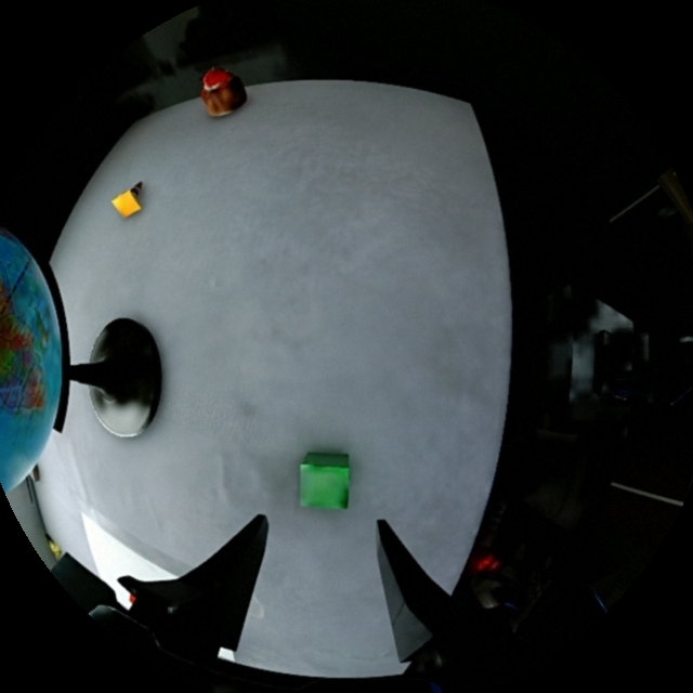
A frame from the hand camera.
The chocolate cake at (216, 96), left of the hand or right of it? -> Left
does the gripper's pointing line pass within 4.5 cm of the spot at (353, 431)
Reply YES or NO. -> YES
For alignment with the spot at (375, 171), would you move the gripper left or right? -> Right
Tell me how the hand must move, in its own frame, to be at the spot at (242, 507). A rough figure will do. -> 6 cm to the left; 4 cm down; 4 cm forward
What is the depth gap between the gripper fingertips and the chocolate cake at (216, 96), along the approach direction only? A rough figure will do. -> 15 cm
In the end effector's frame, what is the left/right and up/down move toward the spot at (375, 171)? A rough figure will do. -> 4 cm to the right; 22 cm up
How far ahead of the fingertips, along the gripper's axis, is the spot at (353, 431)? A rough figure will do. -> 6 cm
